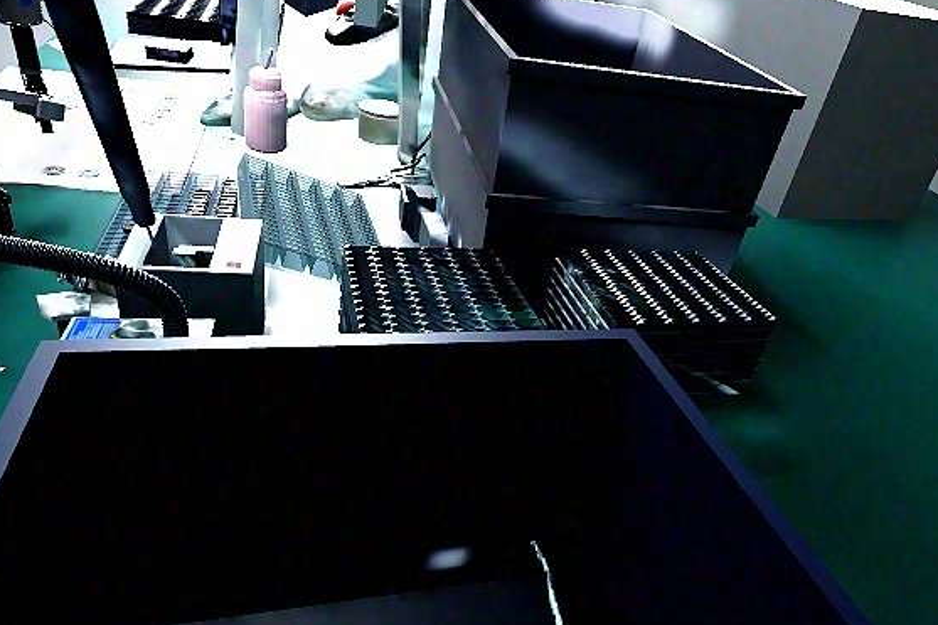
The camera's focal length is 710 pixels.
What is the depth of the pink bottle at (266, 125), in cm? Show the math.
Actual size: about 13.8 cm
Endpoints: (266, 75), (266, 152)
Size in pixels = 152 - 75 = 77 px
Distance from the camera = focal length * actual size / size in pixels = 710 * 13.8 / 77 = 127.2 cm
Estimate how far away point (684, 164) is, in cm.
94.9
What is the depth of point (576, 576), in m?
0.595
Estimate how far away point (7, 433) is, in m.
0.338
